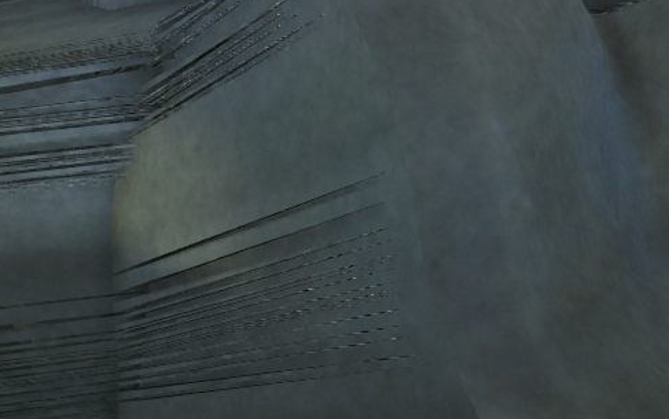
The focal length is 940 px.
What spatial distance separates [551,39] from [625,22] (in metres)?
0.034

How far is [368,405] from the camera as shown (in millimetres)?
80

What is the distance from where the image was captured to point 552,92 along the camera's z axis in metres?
0.087

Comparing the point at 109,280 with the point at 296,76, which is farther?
the point at 109,280

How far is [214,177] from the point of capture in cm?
9.5

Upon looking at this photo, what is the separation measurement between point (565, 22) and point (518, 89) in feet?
0.051

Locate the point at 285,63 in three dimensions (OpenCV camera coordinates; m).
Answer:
(-0.005, -0.013, 0.086)

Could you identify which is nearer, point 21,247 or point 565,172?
point 565,172

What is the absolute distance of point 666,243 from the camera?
0.101m

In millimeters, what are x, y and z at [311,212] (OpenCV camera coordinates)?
(-2, 0, 85)

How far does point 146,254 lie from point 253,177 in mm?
22

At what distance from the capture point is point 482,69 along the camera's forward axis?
0.079 meters

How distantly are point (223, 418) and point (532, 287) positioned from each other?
3.8 cm

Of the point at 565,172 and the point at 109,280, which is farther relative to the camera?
the point at 109,280

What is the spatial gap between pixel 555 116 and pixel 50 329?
6.5cm

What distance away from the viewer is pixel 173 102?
10.0 cm

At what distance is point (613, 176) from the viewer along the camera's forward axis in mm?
99

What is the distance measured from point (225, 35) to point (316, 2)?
14mm

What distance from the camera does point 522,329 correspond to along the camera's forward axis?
75 mm

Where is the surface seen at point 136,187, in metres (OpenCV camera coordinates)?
(-0.022, -0.002, 0.106)

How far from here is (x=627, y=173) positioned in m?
0.104
